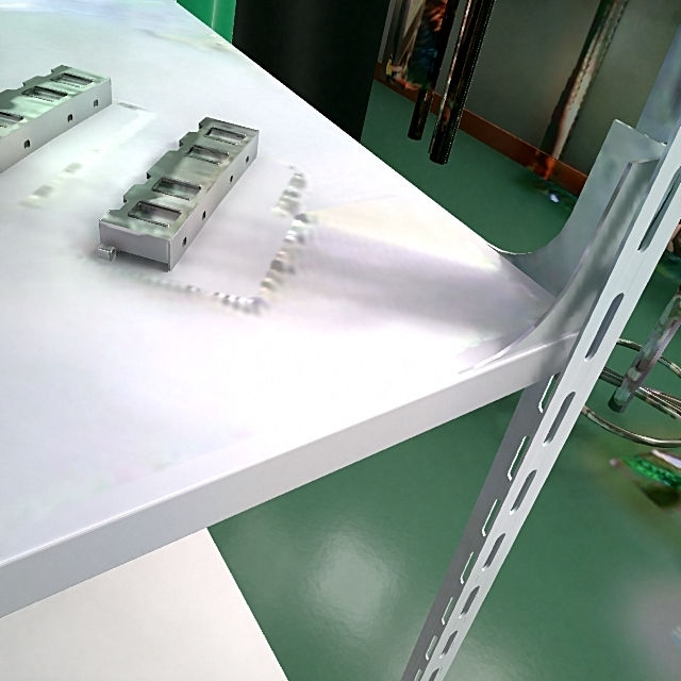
### Less than 100 millimeters between the lens and the point at (213, 327)?
no

### How far from the camera would you say the point at (88, 629) is in mm?
about 747 millimeters

### Which is nearer to the camera, would you say: the point at (154, 567) or the point at (659, 441)?
the point at (154, 567)

### Where along the depth axis is the point at (426, 32), counting from the camera in mm?
about 1620 millimeters

### I'd like to know which is nearer the camera: the point at (112, 671) or the point at (110, 18).
the point at (110, 18)

